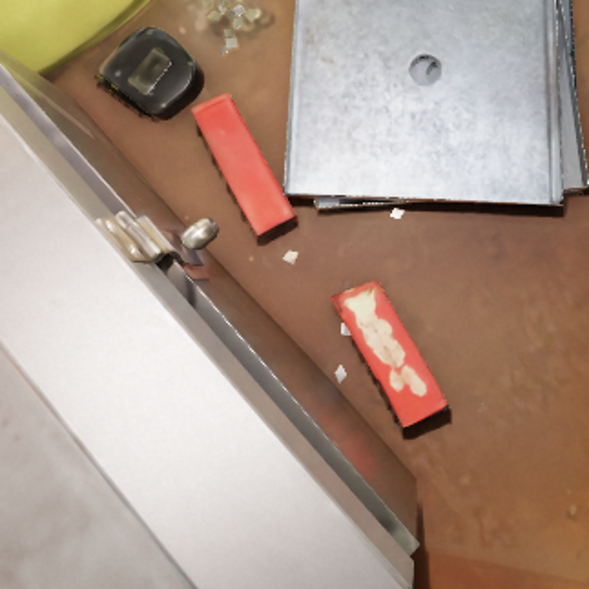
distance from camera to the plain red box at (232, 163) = 60.3 cm
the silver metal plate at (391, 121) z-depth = 59.3 cm
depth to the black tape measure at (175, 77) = 62.2 cm
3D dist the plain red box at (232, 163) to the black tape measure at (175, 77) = 9.9 cm
